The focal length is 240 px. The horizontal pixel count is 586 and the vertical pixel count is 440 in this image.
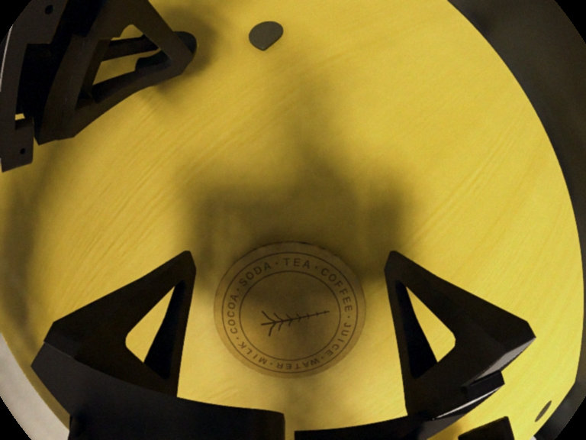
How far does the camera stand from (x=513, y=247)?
0.14 metres

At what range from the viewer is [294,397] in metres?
0.14

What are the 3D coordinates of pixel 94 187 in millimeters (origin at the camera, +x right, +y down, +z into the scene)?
(-154, -25, 136)

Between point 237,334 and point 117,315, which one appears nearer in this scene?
point 117,315

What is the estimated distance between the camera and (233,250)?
5.50 inches

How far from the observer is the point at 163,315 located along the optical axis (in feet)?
0.46

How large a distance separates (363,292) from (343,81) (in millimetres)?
140

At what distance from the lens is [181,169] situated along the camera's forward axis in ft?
0.45

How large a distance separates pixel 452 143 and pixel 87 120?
219mm

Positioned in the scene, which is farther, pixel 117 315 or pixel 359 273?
pixel 359 273

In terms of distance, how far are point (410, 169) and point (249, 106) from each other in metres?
0.11

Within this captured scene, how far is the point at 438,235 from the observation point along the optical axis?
0.14 metres

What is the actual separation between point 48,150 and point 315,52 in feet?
0.85

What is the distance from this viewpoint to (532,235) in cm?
14.5

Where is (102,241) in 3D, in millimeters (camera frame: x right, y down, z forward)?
(-144, 16, 137)

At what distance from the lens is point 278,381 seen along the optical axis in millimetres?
142
